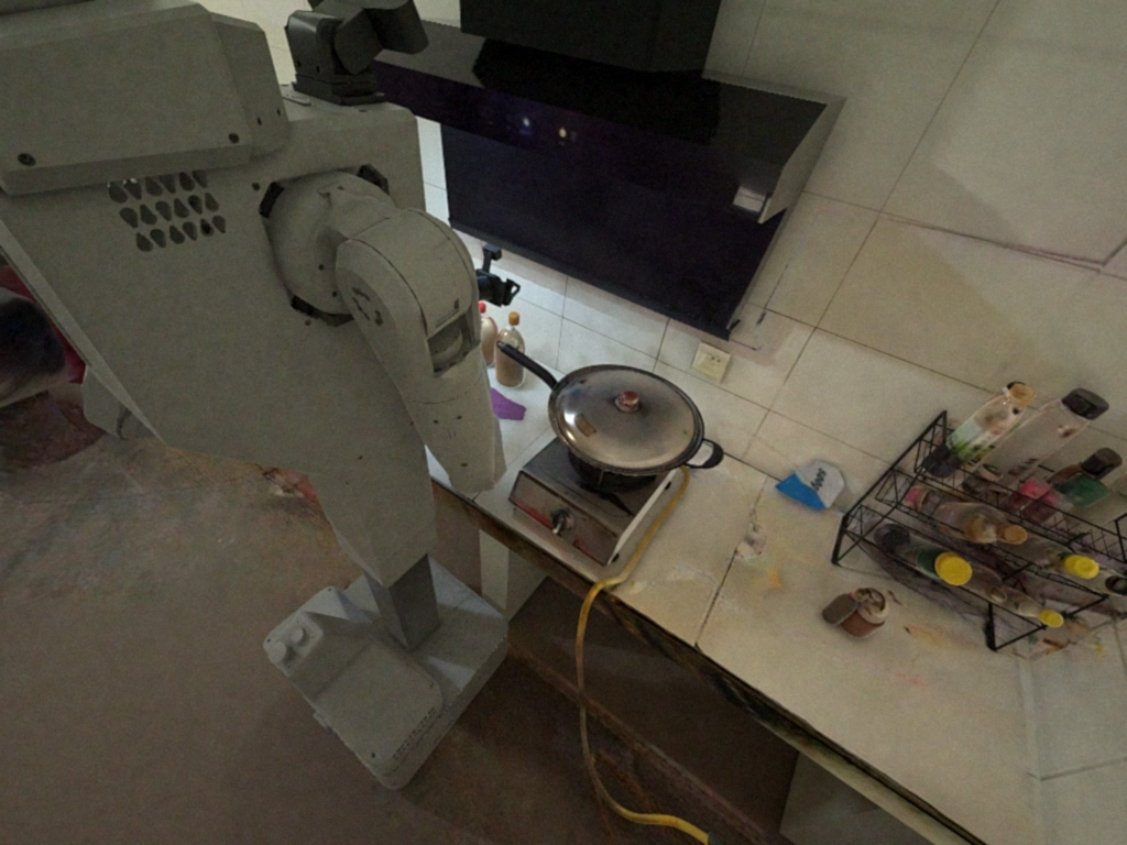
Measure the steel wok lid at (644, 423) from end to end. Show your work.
True span ≈ 32.8 cm
Endpoints: (554, 408), (697, 432)
Span in the image = sqrt((697 - 554)^2 + (432 - 408)^2) = 145 px
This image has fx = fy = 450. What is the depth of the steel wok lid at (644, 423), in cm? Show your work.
Depth = focal length * true span / span in the image = 450 * 32.8 / 145 = 101.8 cm
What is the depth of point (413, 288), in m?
0.43
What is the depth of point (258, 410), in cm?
54.6
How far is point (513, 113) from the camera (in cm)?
82.0
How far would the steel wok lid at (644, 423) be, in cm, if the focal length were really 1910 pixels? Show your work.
Depth = focal length * true span / span in the image = 1910 * 32.8 / 145 = 432.1 cm
